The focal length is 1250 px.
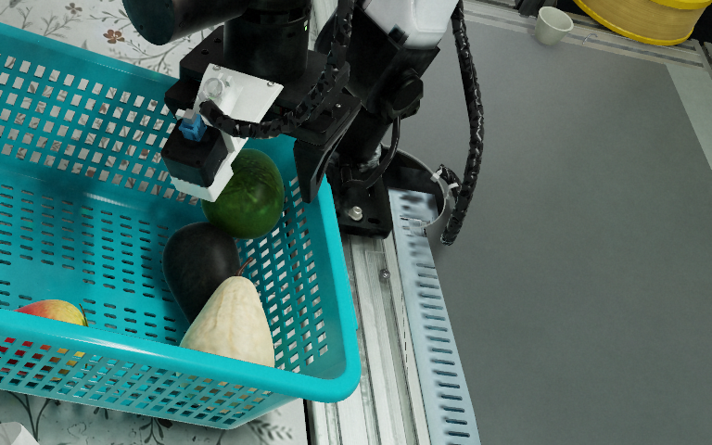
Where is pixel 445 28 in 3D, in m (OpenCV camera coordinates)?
(0.070, -0.153, 0.981)

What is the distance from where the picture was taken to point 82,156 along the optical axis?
997mm

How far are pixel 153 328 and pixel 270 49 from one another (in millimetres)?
218

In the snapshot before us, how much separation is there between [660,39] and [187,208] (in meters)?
0.683

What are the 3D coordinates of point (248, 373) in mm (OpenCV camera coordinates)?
(-65, 91, 756)

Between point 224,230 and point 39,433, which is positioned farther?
point 224,230

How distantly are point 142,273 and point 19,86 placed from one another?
0.223 metres

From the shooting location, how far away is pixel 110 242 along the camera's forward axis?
3.008ft

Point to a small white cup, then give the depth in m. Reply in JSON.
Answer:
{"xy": [546, 32], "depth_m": 1.328}

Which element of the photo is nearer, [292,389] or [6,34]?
[292,389]

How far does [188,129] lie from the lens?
0.765m

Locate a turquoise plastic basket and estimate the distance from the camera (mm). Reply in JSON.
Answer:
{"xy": [335, 383], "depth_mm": 789}

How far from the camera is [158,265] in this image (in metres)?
0.926

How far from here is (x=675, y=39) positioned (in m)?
1.431

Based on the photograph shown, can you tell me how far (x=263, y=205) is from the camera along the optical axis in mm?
892

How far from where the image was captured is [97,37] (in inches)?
43.40

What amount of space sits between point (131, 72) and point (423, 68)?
242mm

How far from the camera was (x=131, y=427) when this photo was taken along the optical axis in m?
0.839
